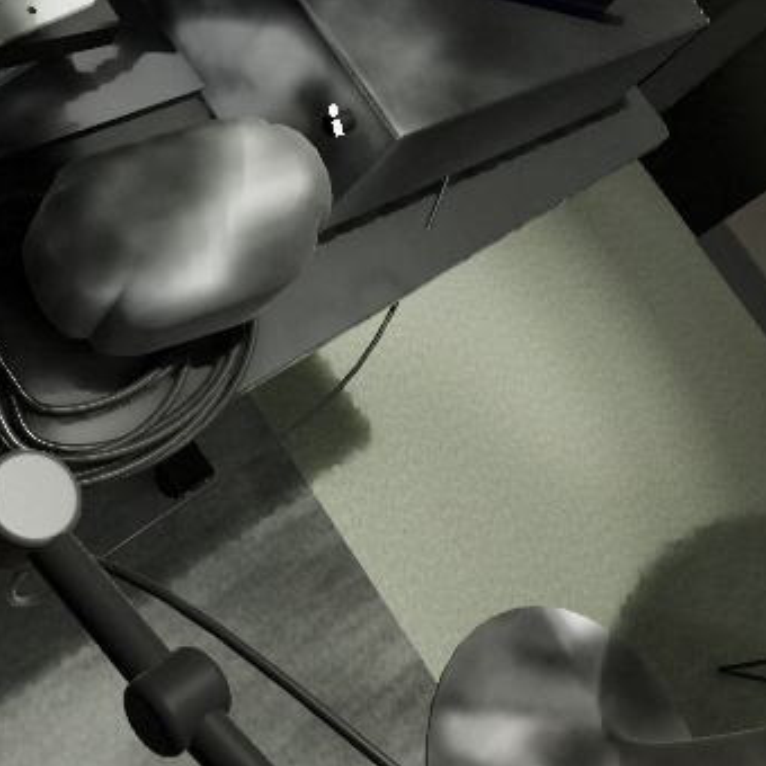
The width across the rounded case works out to 0.114 metres.
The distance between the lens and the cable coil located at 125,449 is 0.572 metres.
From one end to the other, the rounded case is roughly 0.169 metres.
